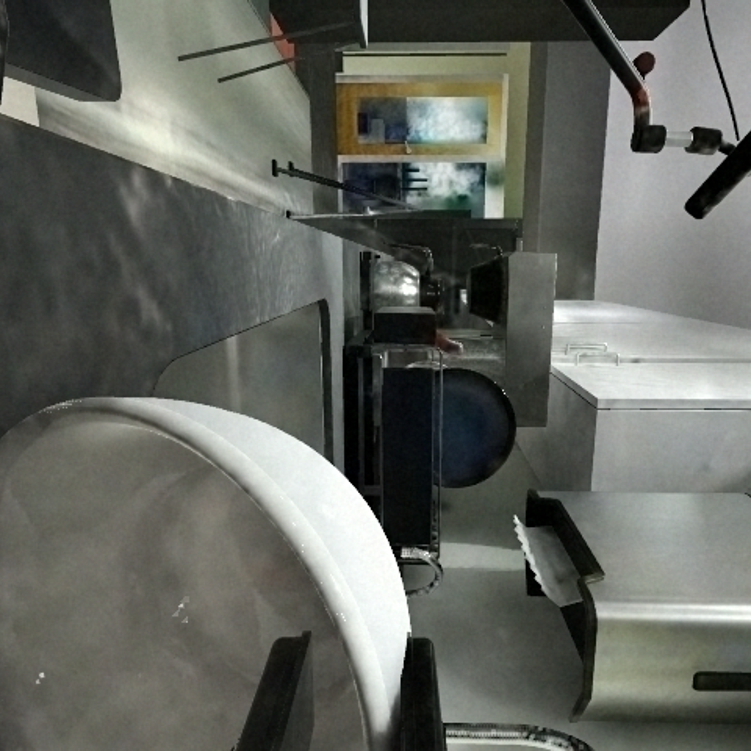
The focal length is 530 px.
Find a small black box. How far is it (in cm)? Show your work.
Location: (423, 321)
Edges: (374, 326), (436, 326)
Size in the image = 436 − 374 = 62 px
Physical size ≈ 10.3 cm
Depth = focal length × physical size ÷ size in the image = 530 × 10.3 ÷ 62 = 88.0 cm
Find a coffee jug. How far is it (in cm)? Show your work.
Location: (391, 277)
Edges: (374, 276), (430, 276)
Size in the image = 430 − 374 = 56 px
Physical size ≈ 14.5 cm
Depth = focal length × physical size ÷ size in the image = 530 × 14.5 ÷ 56 = 137.2 cm
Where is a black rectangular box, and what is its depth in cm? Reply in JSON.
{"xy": [415, 470], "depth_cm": 90.2}
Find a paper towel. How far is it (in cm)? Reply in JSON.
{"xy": [559, 579], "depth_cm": 71.7}
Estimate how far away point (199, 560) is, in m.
0.160
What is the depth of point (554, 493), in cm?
89.5
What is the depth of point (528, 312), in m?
1.237
